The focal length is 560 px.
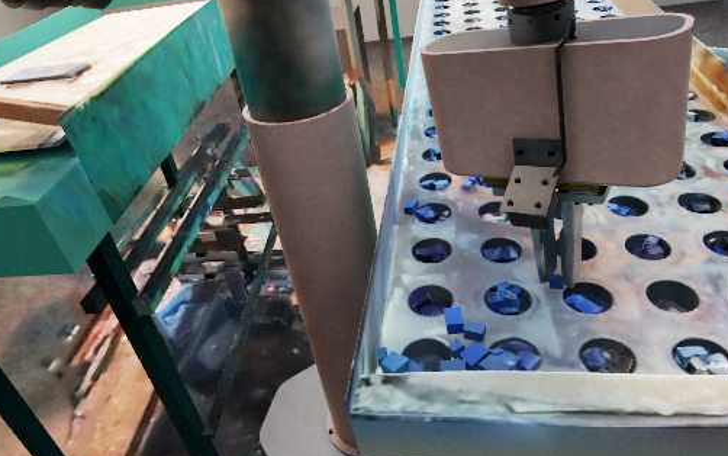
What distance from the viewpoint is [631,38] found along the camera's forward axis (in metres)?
0.264

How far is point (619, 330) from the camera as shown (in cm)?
36.9

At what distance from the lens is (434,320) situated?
40.1cm

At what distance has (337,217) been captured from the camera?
0.903 metres

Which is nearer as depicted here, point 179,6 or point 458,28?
point 458,28

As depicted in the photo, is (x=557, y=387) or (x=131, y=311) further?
(x=131, y=311)

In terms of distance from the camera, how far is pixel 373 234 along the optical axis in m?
0.986

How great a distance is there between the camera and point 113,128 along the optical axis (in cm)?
79.1

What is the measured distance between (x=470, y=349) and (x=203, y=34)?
94.8 cm

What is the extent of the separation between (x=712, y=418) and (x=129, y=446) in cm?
142.4

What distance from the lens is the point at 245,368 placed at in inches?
61.05

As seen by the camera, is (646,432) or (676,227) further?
(676,227)

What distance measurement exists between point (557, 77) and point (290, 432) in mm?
1208

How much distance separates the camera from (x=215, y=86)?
44.60 inches

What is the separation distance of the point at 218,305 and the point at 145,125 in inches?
40.06

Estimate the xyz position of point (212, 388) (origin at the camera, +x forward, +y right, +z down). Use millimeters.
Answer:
(1510, -404, 427)

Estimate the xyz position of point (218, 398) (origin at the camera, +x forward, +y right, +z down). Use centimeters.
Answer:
(111.5, -28.7, 33.5)
